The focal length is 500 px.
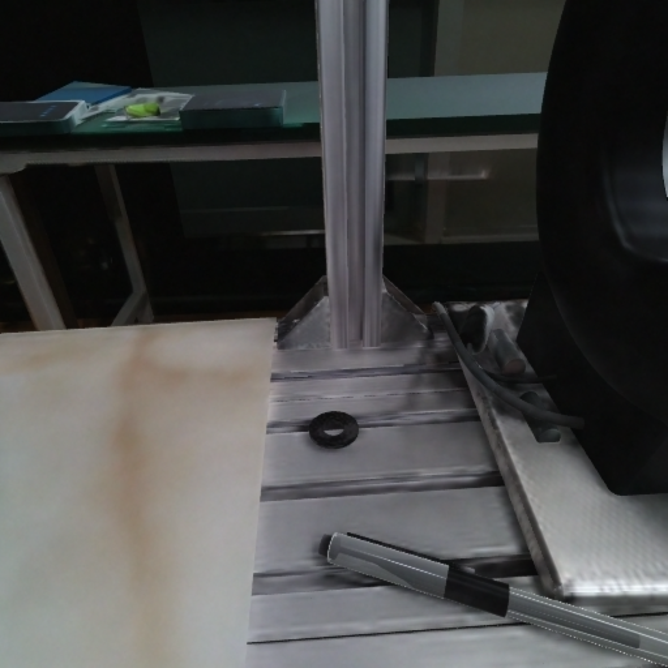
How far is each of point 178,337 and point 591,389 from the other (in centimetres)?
23.0

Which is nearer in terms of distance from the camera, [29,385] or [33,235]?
[29,385]

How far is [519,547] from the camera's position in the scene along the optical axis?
18.8 cm

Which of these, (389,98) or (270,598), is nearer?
(270,598)

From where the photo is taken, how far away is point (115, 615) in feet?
0.561

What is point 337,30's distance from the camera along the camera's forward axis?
210 millimetres

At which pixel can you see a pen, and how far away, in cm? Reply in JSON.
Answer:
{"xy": [599, 633], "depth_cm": 15.4}

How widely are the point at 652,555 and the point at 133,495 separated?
0.201 meters

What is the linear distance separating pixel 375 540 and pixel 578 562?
0.071m

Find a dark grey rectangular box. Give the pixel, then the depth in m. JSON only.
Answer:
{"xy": [269, 114], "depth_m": 0.870}

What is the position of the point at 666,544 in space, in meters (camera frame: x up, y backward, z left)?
(-0.075, -0.179, -0.119)

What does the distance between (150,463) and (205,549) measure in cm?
5.6

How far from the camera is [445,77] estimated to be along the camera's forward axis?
4.606 feet

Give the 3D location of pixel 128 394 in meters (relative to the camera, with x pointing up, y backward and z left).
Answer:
(-0.032, -0.268, 0.110)

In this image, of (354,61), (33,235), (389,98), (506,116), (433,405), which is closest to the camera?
(354,61)

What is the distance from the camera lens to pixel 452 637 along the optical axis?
0.533ft

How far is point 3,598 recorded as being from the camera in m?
0.177

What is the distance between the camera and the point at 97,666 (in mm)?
158

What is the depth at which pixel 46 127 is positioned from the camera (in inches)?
34.60

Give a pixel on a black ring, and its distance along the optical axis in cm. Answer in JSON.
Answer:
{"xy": [324, 437], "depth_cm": 23.6}
